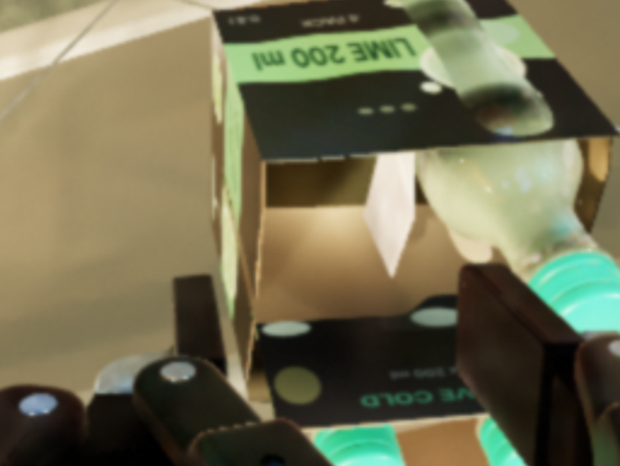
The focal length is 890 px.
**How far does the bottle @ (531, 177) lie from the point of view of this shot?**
0.274 m.

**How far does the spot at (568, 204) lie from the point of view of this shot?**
0.273 m.

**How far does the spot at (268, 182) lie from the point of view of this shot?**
0.347 m.

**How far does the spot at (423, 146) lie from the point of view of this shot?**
0.272 m.

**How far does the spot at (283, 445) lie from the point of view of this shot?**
0.092 m.

